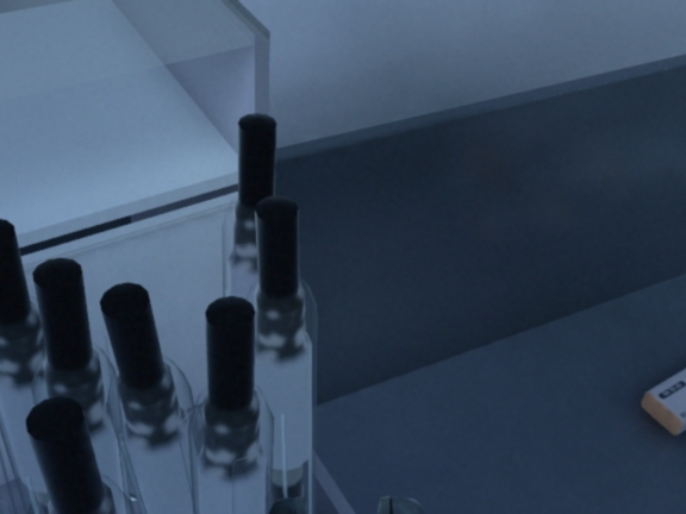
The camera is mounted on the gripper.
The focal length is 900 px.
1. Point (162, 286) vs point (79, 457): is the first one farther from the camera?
Yep.
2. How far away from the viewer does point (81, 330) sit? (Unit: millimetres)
Approximately 107 mm.
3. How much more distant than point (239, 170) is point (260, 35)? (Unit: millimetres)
29 mm more distance.
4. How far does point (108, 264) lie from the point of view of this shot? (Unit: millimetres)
Close to 175 mm.
